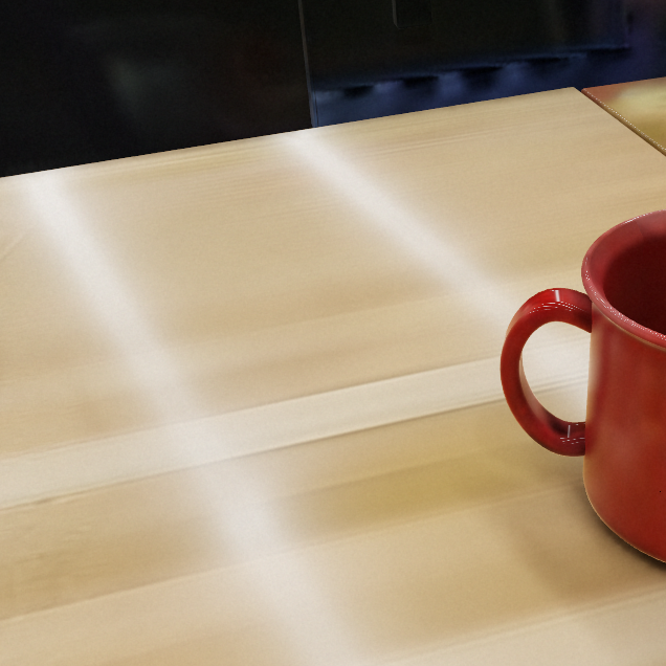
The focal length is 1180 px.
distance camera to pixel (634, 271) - 14.4 inches.
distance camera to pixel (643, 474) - 13.2 inches.
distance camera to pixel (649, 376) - 12.5 inches.
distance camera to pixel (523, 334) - 13.9 inches.
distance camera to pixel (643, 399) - 12.7 inches.
